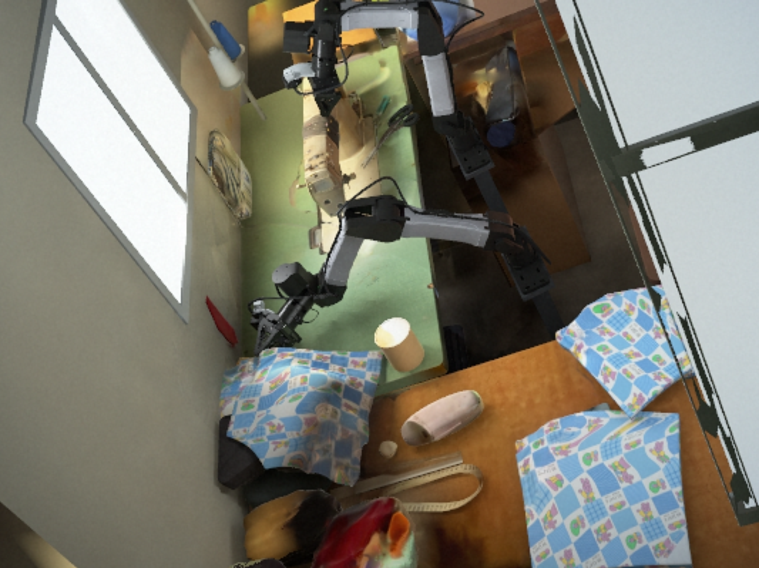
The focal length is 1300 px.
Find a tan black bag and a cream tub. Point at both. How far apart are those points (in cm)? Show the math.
Tan black bag: at (302, 527), depth ~ 267.7 cm
Cream tub: at (399, 350), depth ~ 289.0 cm
Difference in the image plane ~ 40.8 cm
Depth difference = 289.0 - 267.7 = 21.3 cm
Total distance = sqrt(difference in the image plane**2 + depth difference**2) = sqrt(40.8**2 + 21.3**2) = 46.0 cm
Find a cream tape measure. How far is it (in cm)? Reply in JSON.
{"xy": [437, 506], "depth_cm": 270.2}
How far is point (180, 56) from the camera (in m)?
3.54
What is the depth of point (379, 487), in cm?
279.6
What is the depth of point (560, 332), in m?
2.80
